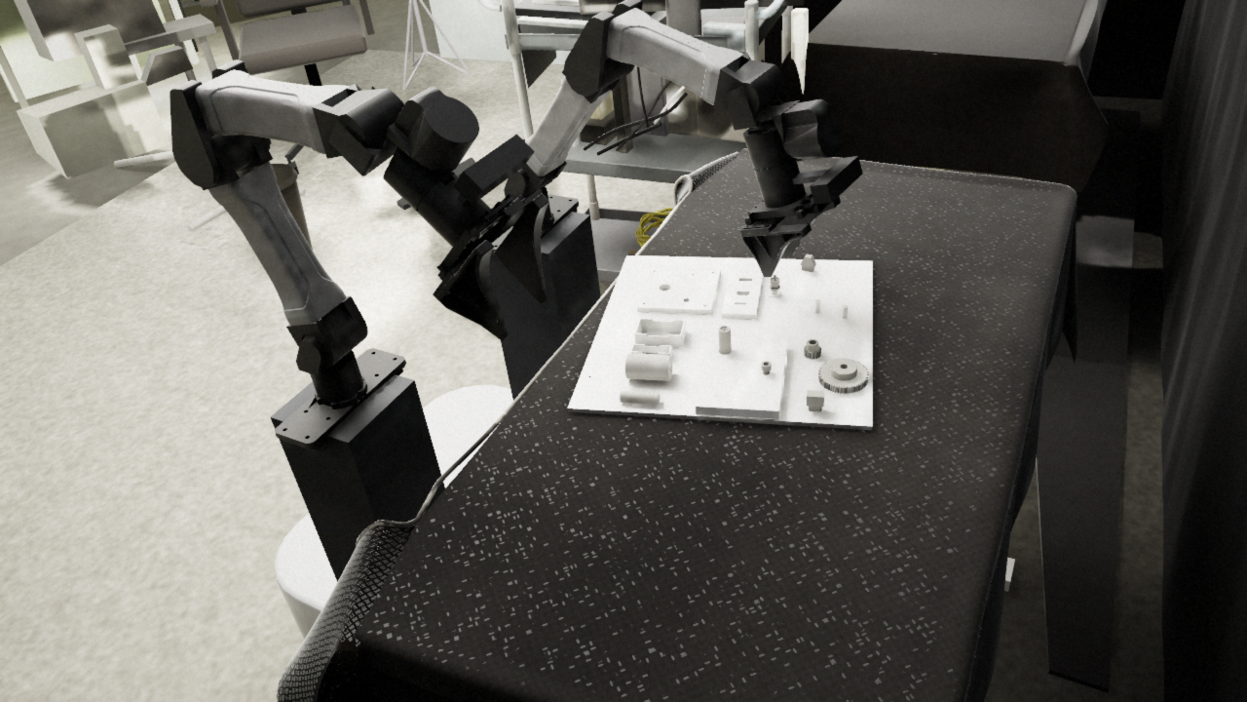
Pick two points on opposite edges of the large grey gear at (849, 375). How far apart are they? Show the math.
Real size ≈ 6.3 cm
Opposite edges: (818, 375), (868, 375)
Size in the image = 868 − 818 = 50 px
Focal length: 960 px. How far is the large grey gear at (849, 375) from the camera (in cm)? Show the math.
Depth = focal length × real size / size in the image = 960 × 6.3 / 50 = 121.0 cm
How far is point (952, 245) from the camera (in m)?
1.490
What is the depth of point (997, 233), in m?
1.505
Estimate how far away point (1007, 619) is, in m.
1.868
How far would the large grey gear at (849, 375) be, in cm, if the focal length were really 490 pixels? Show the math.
Depth = focal length × real size / size in the image = 490 × 6.3 / 50 = 61.7 cm
